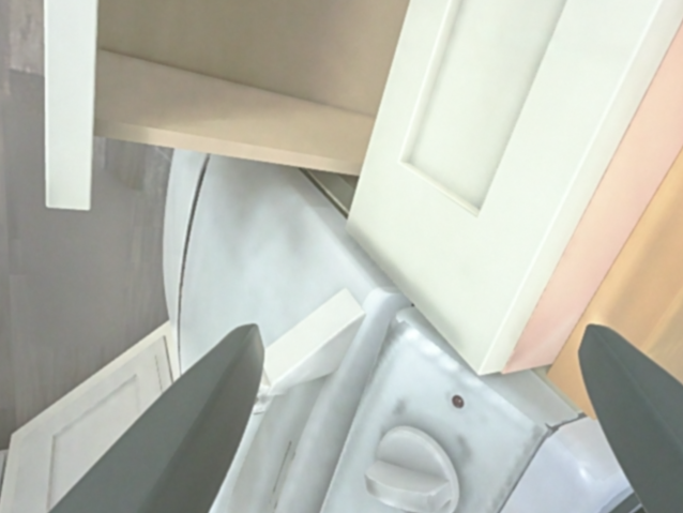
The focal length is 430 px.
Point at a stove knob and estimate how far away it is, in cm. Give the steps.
Location: (423, 478)
Endpoints: (376, 453), (459, 497)
Size in the image = √((459 − 376)² + (497 − 453)²) = 94 px
Actual size ≈ 5.4 cm
Distance = focal length × actual size ÷ size in the image = 430 × 5.4 ÷ 94 = 24.7 cm
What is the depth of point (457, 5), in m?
0.23
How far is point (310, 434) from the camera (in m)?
0.30
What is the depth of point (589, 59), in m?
0.16
